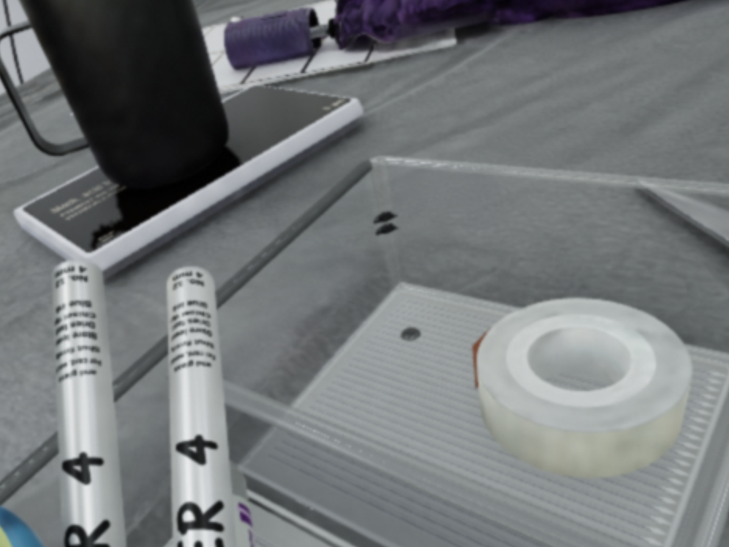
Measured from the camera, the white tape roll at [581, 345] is 19.4 centimeters away.
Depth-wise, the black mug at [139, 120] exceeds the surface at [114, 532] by 19.3 centimeters.
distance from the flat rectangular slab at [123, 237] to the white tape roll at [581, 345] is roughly 21.8 centimeters
